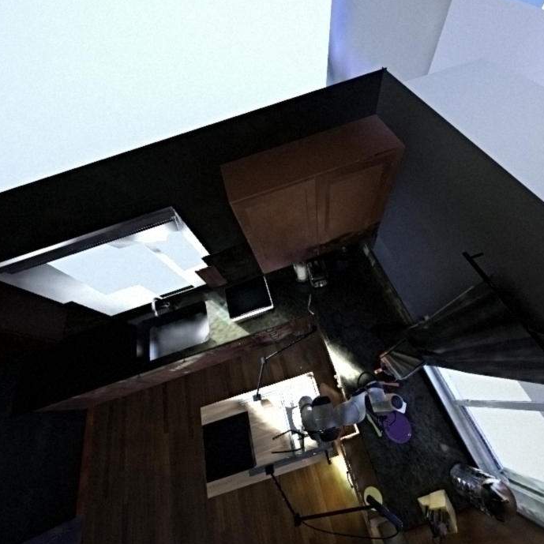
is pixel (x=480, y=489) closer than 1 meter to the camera no
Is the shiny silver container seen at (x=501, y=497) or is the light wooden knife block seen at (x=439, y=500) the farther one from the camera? the light wooden knife block
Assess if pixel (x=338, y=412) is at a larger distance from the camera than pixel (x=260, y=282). no
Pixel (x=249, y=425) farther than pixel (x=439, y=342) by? approx. 0.55 meters
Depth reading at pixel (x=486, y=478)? approx. 1.30 meters
